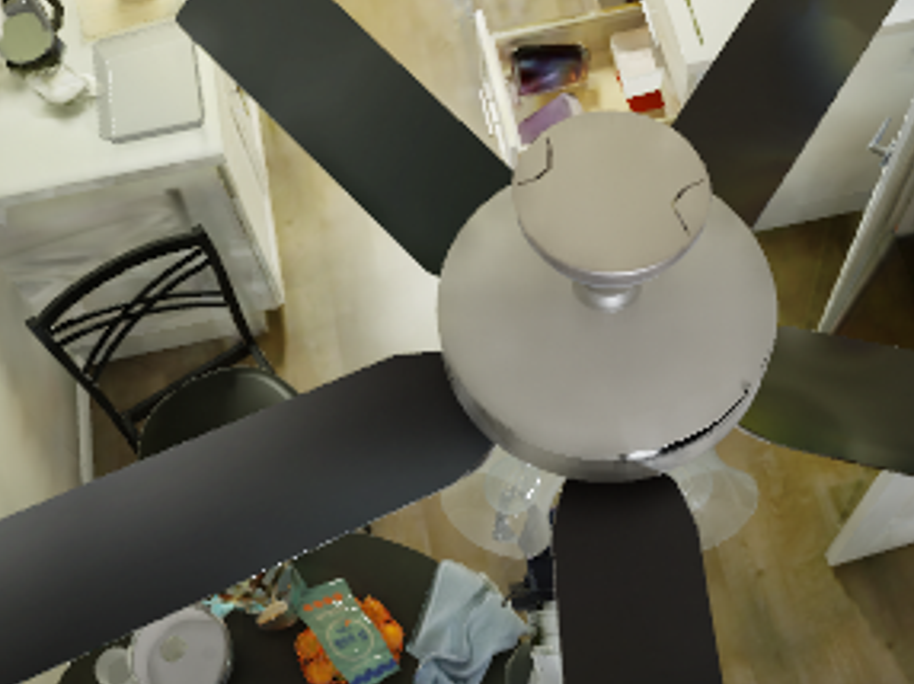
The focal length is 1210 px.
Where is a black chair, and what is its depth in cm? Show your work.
Position in the image: (222, 397)
Edges: (86, 392), (239, 306)
Apparent size = √((239 - 86)² + (392 - 306)²) = 176 px
Physical size ≈ 41.1 cm
Depth = focal length · physical size / apparent size = 1210 · 41.1 / 176 = 282.6 cm
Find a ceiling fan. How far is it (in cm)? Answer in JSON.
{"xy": [602, 231], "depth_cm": 86.8}
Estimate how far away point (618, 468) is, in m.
1.00
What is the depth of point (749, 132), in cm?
123.1
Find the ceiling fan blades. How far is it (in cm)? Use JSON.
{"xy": [634, 605], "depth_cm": 101.9}
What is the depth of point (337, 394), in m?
1.10
